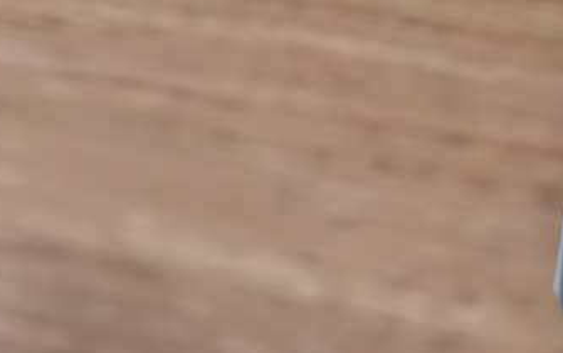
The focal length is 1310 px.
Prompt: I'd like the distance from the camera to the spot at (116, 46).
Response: ~5.1 inches

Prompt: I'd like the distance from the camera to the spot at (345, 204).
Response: ~4.9 inches

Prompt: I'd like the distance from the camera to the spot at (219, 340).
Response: ~4.7 inches

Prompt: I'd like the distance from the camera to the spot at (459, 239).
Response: ~4.9 inches

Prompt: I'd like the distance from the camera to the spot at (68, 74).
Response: ~5.1 inches

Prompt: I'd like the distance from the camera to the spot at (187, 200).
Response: ~4.9 inches

